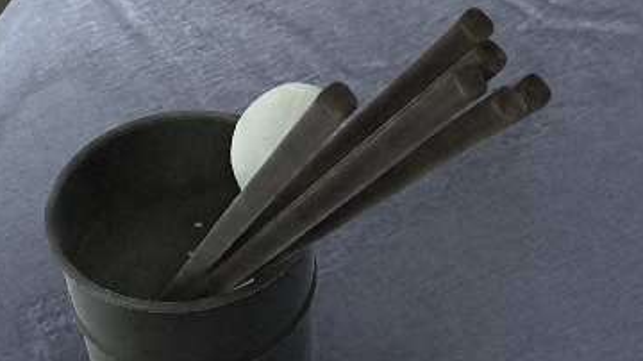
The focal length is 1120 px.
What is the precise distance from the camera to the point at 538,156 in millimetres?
491

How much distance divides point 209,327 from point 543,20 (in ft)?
0.994

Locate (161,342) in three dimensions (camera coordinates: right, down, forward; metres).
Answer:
(-0.046, 0.047, 0.323)

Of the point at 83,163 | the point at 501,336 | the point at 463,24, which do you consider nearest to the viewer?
the point at 463,24

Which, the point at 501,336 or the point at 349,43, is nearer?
the point at 501,336

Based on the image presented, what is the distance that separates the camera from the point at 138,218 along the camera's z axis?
1.274 ft

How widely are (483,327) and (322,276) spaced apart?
66 mm

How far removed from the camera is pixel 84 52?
1.797ft

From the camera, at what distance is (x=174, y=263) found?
412mm

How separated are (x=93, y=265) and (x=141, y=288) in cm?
3.7

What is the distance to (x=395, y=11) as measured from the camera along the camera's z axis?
1.859 feet

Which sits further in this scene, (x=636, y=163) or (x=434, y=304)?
(x=636, y=163)

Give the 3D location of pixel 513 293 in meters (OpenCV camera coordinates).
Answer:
(0.074, 0.044, 0.437)

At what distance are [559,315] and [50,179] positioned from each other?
0.728 ft

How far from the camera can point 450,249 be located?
1.489ft

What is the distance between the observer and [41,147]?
0.500 metres

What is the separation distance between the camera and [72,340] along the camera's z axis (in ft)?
1.390
